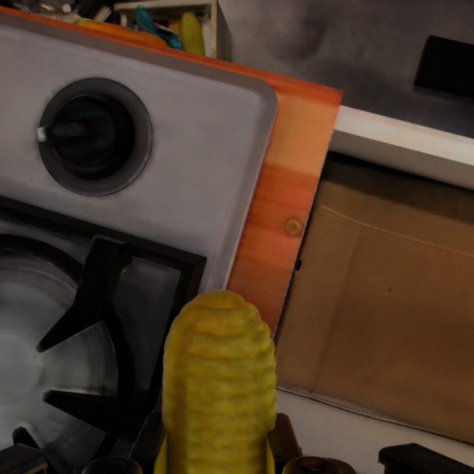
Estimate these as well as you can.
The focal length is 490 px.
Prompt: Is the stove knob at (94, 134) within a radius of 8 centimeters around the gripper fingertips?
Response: no

